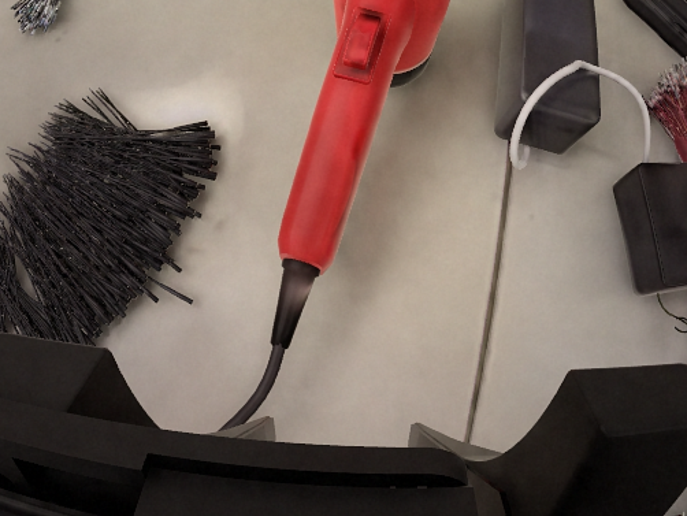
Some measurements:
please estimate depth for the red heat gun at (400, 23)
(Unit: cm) The depth is 22 cm.
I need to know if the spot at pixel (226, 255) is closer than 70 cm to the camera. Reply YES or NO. YES
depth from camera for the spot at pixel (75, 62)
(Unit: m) Roughly 0.31 m.
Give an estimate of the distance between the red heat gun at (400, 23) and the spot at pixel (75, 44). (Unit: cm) That's roughly 26 cm.
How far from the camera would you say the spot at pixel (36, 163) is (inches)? Approximately 11 in.
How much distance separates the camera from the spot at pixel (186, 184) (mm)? Close to 288 mm.
